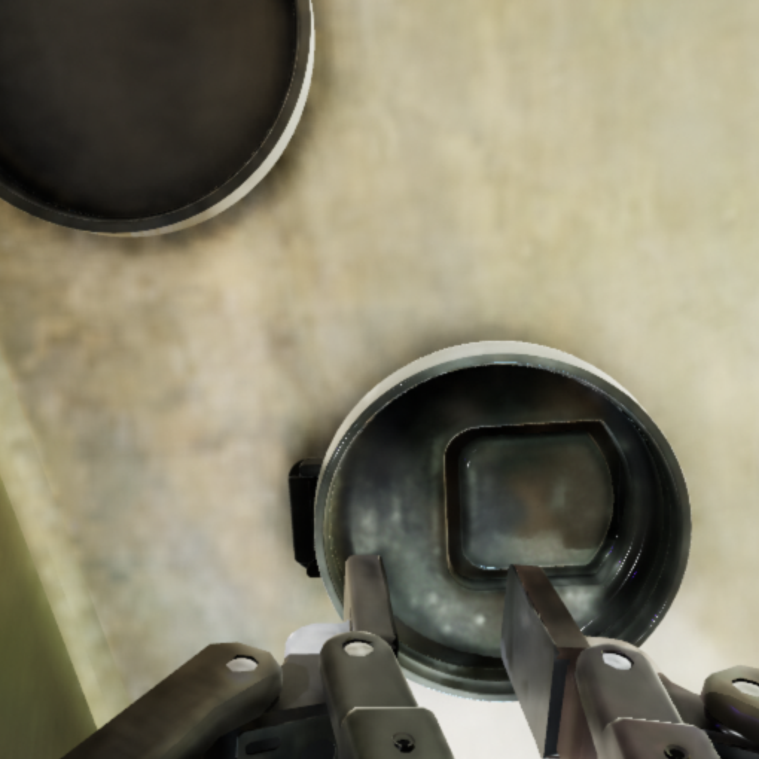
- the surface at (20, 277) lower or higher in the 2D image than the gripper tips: Higher
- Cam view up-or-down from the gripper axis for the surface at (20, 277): Up
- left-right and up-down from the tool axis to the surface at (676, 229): 71 millimetres to the right / 80 millimetres up
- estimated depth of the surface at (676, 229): 213 millimetres
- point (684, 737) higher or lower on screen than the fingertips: Lower
